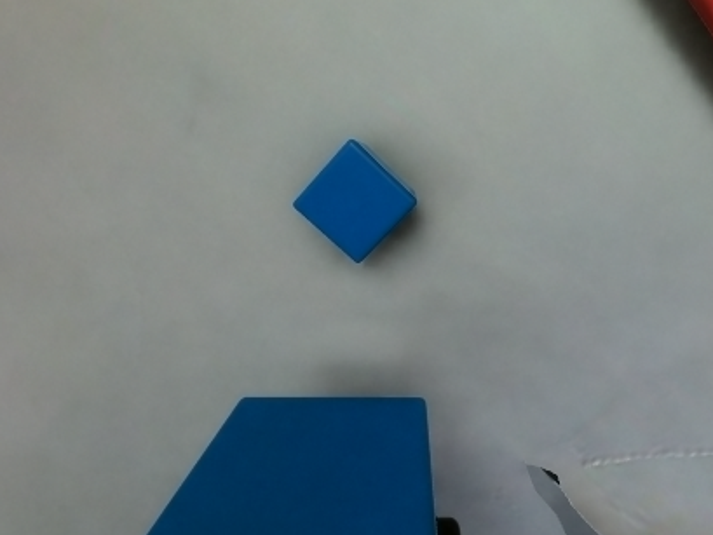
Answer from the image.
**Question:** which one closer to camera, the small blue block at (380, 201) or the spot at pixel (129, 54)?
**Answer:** That would be the small blue block at (380, 201).

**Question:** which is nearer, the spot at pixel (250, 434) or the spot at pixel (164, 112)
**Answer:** Closer: the spot at pixel (250, 434)

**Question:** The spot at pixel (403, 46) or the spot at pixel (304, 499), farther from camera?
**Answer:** The spot at pixel (403, 46) is farther.

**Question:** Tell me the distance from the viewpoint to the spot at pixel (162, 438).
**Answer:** It's roughly 192 mm from the lens.

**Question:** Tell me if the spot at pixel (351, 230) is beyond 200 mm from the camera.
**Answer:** No

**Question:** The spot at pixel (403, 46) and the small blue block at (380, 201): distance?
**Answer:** About 61 mm, straight-line.

